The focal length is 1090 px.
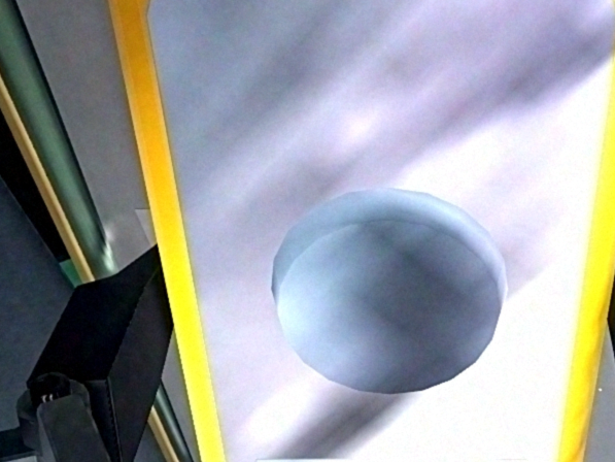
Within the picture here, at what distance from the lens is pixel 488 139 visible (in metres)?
0.16

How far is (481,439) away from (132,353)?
0.241ft

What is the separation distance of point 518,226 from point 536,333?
0.03 meters

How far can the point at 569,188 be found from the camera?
0.551 ft

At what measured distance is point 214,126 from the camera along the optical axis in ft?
0.54

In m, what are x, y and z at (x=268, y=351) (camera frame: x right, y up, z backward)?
(-0.007, -0.021, -0.199)

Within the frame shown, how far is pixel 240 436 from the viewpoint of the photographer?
21.6cm

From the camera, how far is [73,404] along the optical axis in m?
0.15

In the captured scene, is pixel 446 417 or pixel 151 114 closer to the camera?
pixel 151 114

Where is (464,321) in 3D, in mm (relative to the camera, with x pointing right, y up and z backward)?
(26, -15, -182)

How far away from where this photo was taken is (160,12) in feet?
0.50

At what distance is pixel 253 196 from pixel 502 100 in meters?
0.04

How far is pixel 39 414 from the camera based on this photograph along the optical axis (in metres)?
0.15

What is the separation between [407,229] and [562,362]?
0.157ft

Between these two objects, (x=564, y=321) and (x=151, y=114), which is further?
(x=564, y=321)

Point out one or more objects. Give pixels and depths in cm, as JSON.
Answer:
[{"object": "yellow-edged rectangular block", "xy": [396, 228], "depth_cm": 16.9}]

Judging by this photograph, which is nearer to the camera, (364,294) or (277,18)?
(277,18)

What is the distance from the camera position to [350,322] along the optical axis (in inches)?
7.24
